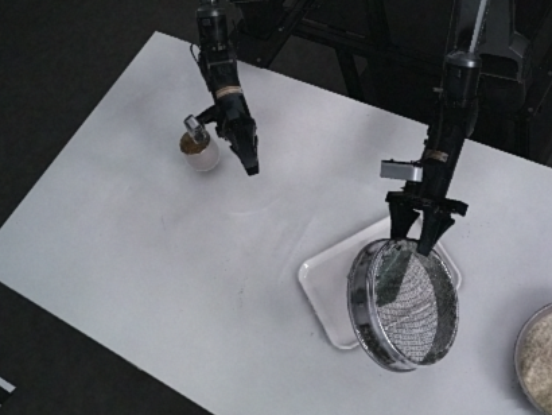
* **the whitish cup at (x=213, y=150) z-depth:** 161 cm
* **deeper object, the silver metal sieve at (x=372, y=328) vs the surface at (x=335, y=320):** The surface at (x=335, y=320)
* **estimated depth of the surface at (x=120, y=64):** 295 cm
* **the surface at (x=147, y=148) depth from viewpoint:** 174 cm
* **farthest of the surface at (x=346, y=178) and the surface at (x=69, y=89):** The surface at (x=69, y=89)
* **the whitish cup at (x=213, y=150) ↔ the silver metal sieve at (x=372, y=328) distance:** 62 cm
